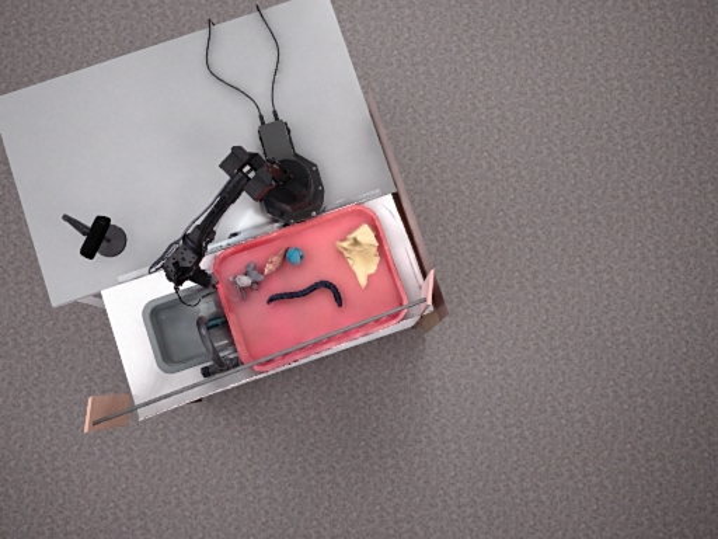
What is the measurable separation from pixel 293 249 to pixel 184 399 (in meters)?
0.43

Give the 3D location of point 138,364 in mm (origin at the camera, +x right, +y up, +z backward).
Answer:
(-515, -221, -2099)

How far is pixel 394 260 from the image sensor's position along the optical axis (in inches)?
83.48

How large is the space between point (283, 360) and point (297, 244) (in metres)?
0.27

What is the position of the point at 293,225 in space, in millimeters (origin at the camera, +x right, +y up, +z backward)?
(-153, 104, -2112)

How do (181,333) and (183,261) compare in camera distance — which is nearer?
(183,261)

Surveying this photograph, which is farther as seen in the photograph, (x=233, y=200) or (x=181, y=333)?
(x=181, y=333)

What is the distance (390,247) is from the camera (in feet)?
6.97

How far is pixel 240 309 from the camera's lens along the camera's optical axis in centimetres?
210.5

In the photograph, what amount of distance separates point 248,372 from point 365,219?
45.0 centimetres

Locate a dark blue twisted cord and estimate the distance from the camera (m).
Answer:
(314, 288), 2.095 m

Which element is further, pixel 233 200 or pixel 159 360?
pixel 159 360

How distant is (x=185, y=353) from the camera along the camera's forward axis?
7.086 ft

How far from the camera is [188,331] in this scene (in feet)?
7.11

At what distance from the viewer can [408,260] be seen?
2.12 metres

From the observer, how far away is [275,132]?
2.09 m

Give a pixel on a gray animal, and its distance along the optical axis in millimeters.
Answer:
[244,280], 2072 millimeters

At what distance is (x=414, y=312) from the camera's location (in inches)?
82.89

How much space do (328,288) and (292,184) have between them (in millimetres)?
265

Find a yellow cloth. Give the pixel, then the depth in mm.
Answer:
(366,243), 2083 mm
